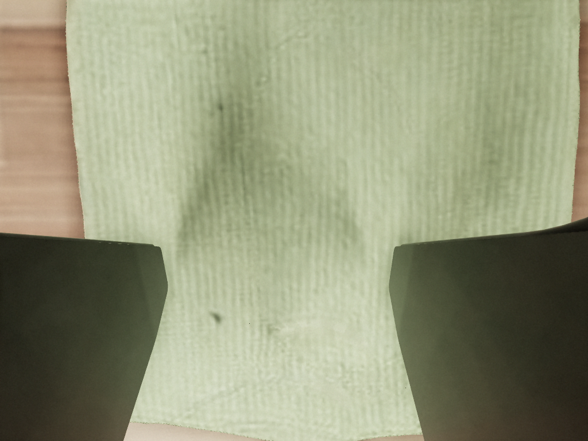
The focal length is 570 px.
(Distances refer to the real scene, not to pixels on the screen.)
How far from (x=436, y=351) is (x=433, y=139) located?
52mm

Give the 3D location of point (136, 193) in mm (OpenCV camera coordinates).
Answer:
(-34, -6, 122)

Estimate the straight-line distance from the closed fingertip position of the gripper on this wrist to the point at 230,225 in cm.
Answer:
1.6

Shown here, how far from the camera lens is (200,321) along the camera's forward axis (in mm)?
129

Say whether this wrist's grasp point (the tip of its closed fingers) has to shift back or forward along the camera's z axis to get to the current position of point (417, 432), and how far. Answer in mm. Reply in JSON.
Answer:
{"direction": "forward", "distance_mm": 19}

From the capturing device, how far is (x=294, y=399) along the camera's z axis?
13.3 centimetres

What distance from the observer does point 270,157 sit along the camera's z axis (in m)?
0.121

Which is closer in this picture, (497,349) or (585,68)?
(497,349)

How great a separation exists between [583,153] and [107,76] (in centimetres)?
10.6

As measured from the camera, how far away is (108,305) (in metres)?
0.083

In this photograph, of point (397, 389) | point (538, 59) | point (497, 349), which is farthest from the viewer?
point (397, 389)

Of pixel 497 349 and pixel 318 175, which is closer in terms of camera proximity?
pixel 497 349

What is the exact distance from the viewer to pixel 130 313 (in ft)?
0.305

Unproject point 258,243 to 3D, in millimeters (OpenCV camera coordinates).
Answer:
(-8, 5, 125)

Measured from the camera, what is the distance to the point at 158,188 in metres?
0.122

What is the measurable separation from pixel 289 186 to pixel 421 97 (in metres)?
0.033

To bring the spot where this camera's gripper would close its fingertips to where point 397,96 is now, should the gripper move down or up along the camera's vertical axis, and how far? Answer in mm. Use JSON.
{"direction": "up", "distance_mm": 35}

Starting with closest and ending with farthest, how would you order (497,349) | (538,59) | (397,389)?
(497,349)
(538,59)
(397,389)

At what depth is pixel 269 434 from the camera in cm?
13.5

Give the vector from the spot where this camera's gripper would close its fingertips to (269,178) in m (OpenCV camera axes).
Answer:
(-0.002, -0.018, 0.007)

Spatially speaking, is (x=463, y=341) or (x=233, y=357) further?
(x=233, y=357)

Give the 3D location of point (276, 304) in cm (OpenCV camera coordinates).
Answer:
(-0.4, 1.9, 12.9)

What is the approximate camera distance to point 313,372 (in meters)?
0.132

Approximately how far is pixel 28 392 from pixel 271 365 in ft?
0.250

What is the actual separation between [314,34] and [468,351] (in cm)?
7.3

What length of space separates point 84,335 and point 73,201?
64 mm

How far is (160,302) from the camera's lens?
0.112 metres
